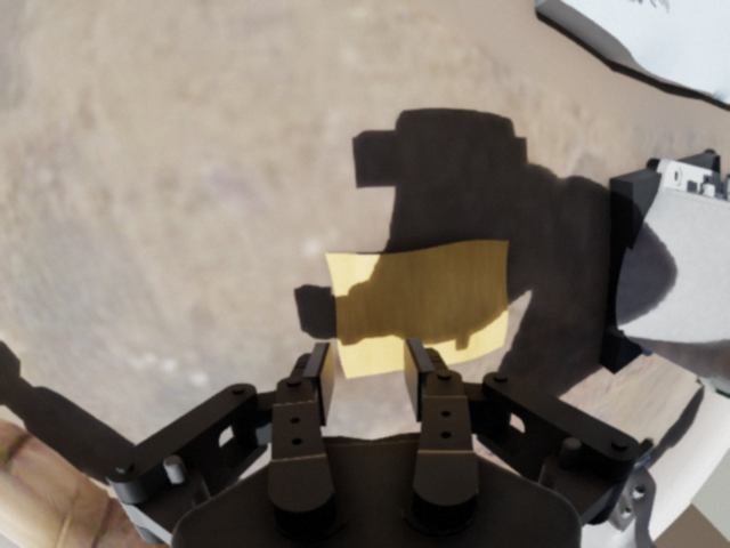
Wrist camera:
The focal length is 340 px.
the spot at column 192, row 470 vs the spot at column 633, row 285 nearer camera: the spot at column 192, row 470
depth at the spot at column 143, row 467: 6.1 cm
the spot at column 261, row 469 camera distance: 6.8 cm
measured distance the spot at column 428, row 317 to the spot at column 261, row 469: 13.7 cm
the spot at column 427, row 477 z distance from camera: 5.4 cm
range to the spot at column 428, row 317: 19.0 cm
